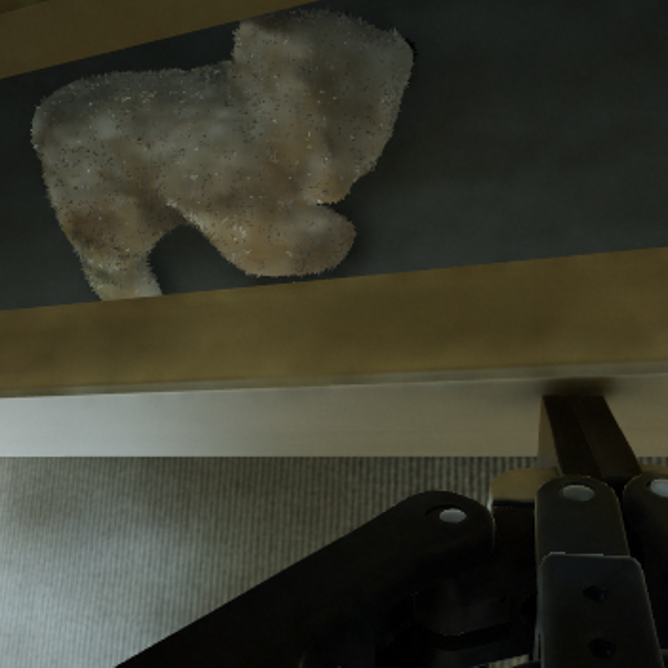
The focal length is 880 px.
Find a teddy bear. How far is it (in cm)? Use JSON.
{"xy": [284, 101], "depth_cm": 33.1}
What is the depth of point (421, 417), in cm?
21.2
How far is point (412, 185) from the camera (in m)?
0.381
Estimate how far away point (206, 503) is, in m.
0.758
